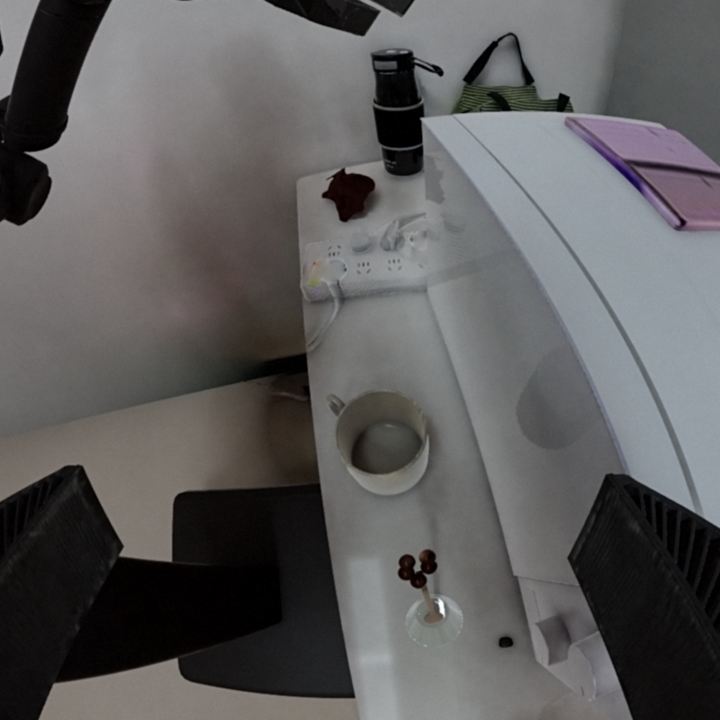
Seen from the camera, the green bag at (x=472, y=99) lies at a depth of 53.9 centimetres.
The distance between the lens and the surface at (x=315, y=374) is 45.1 centimetres.
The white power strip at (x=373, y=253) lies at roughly 50.0 centimetres from the camera.
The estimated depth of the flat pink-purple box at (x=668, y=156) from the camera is 19.9 centimetres.
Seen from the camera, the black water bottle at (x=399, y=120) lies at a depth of 53.5 centimetres.
